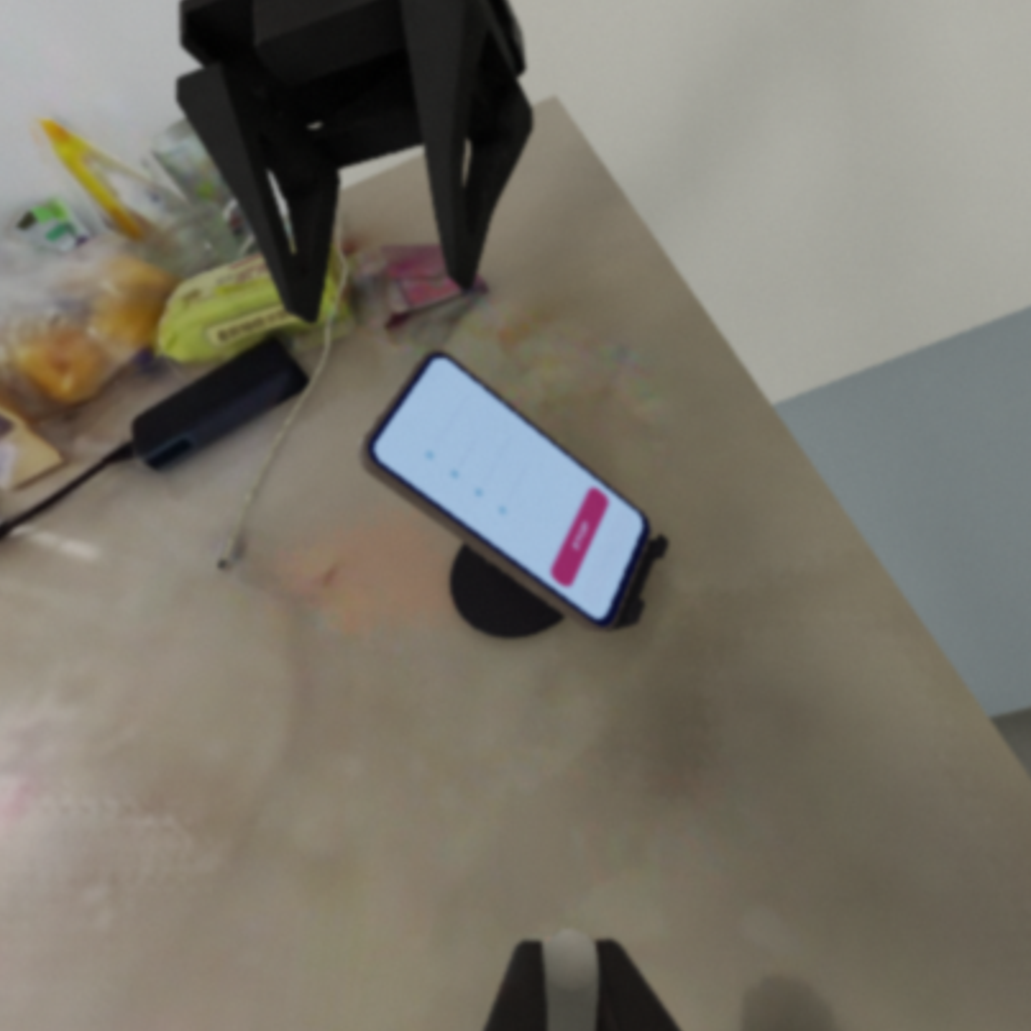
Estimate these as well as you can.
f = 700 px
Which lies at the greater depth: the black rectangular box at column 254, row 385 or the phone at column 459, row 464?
The black rectangular box.

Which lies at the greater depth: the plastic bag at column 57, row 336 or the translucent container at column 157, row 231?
The translucent container.

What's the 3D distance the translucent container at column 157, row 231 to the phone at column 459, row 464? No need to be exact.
71 cm.

